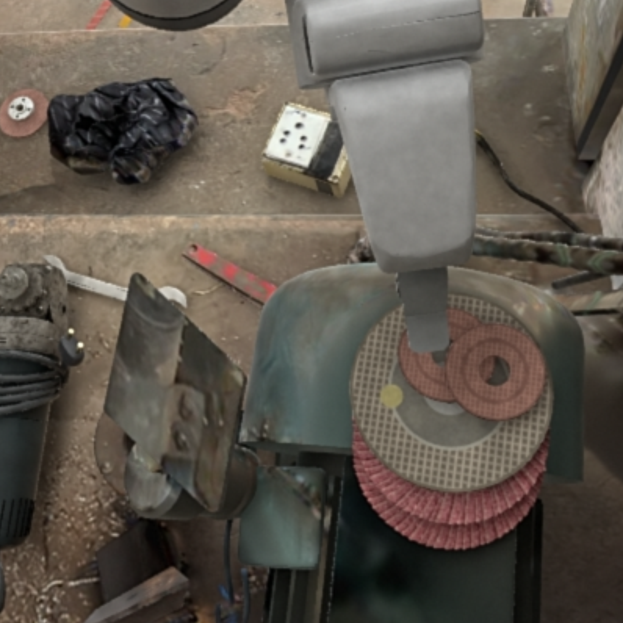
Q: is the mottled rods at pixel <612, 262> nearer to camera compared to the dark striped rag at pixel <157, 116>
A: Yes
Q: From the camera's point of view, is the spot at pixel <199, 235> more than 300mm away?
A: Yes
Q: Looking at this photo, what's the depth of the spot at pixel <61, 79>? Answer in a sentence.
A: The range from the camera to the spot at pixel <61, 79> is 846mm.
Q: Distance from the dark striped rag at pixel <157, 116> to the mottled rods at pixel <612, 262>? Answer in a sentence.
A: The distance of the mottled rods at pixel <612, 262> from the dark striped rag at pixel <157, 116> is about 508mm.
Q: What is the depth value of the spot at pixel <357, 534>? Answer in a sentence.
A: Measured from the camera, the spot at pixel <357, 534> is 403mm away.
